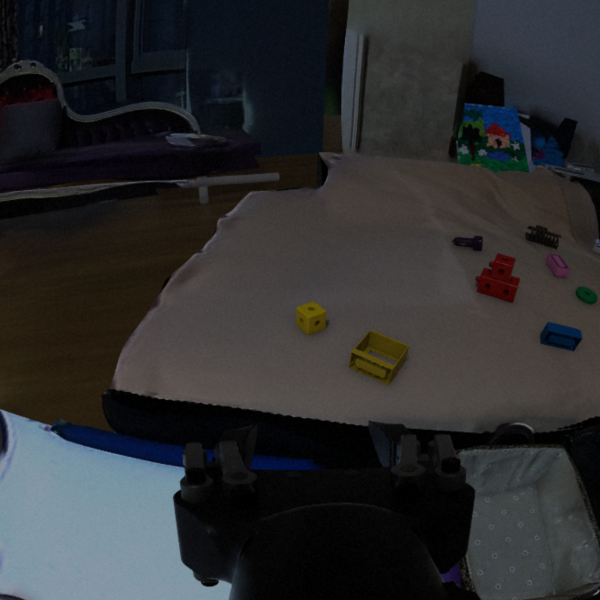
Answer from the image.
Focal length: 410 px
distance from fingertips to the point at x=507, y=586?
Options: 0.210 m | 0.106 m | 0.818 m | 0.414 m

0.414 m

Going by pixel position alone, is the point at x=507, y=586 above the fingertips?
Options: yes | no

no

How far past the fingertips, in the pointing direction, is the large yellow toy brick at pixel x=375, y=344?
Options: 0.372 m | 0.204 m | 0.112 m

0.372 m

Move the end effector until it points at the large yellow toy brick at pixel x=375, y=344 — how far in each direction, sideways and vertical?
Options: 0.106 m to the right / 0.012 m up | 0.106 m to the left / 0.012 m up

0.106 m to the right / 0.012 m up

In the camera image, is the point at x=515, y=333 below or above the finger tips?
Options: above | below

above

